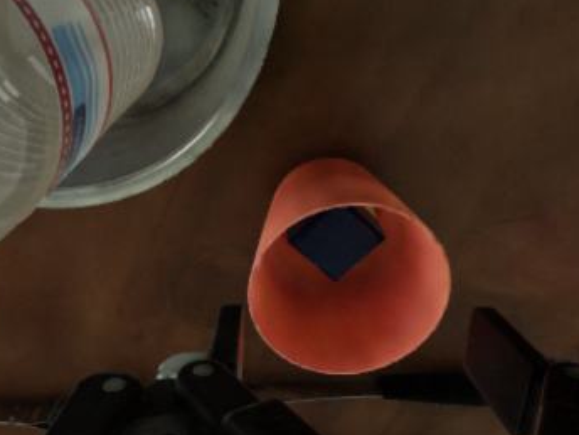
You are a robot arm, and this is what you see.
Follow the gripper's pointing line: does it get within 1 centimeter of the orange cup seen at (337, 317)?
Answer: no
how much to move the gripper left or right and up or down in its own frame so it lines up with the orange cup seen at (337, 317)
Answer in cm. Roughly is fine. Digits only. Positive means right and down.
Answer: (1, 3)
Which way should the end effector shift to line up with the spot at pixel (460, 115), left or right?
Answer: right
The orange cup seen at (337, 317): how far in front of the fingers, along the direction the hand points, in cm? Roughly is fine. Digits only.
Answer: 7
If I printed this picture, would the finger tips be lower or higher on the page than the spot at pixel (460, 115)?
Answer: lower
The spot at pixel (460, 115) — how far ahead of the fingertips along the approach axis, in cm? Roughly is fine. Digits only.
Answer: 10
